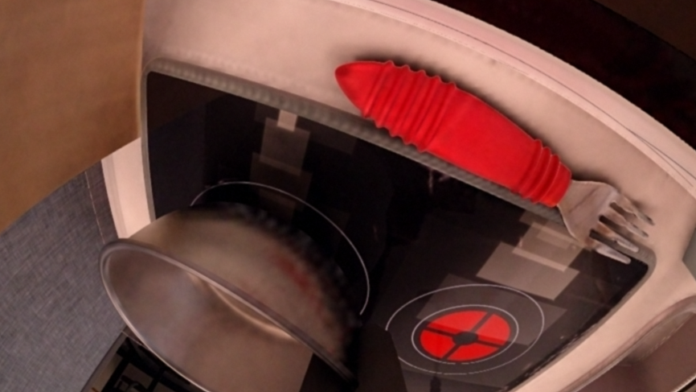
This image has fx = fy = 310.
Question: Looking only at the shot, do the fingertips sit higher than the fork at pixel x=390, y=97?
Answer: No.

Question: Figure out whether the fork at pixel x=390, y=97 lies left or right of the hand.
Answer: Should be right.

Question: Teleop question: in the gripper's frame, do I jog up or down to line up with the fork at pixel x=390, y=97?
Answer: The gripper should go up.

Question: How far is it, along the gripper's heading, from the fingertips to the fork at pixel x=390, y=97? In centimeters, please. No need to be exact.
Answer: Something like 3 cm.

